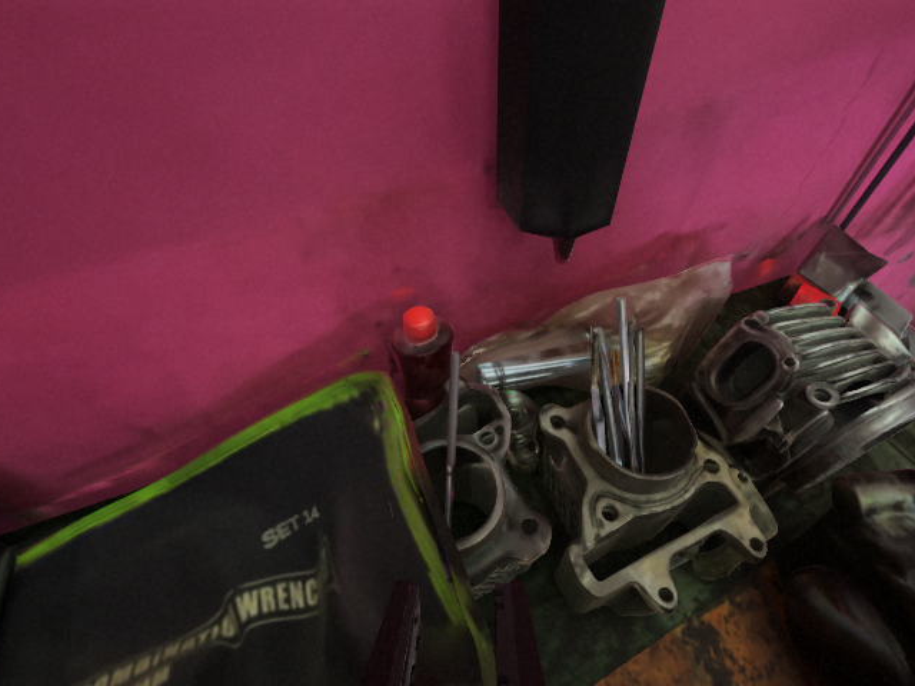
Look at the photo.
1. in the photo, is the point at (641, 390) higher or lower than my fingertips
The point at (641, 390) is higher in the photo.
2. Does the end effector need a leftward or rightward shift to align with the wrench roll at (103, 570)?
Should be left.
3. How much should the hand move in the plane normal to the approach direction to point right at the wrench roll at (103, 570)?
Move 219mm left and 99mm down.
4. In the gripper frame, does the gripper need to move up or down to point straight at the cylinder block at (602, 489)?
You'd move down.
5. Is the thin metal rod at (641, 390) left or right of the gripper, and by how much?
104mm right.
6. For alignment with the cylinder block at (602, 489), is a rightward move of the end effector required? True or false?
True.
